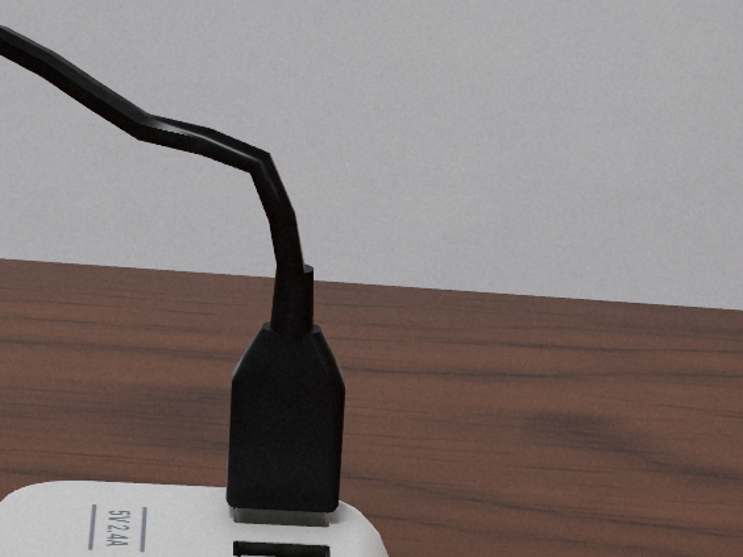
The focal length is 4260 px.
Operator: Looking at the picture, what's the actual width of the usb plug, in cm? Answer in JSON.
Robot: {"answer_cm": 1.6}
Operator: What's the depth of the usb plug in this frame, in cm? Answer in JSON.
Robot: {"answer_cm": 58.1}
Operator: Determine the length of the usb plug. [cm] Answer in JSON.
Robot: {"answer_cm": 3.5}
